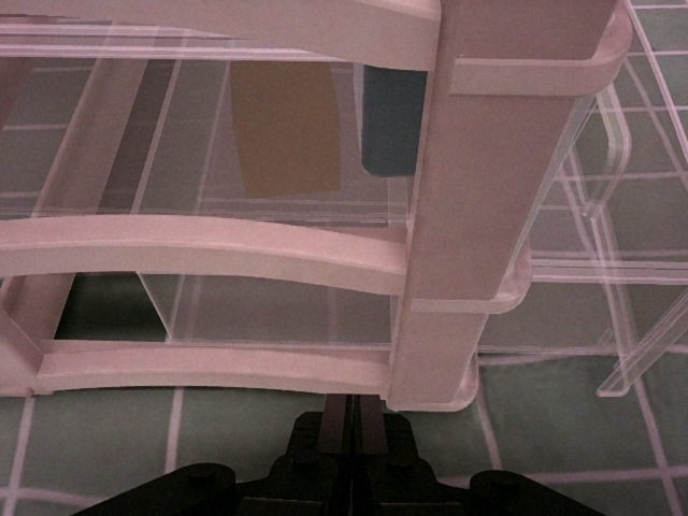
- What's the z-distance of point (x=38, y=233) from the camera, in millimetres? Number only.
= 124
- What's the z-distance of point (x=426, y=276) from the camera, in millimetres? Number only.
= 123
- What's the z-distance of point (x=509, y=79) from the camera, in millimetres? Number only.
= 83
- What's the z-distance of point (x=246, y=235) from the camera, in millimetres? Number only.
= 124
